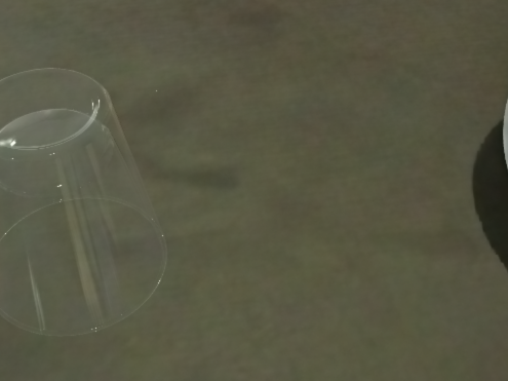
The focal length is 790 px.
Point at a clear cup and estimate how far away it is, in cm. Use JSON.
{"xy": [76, 195], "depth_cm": 27.1}
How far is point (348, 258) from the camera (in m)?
0.339
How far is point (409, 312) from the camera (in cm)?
31.9
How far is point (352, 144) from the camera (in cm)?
39.0
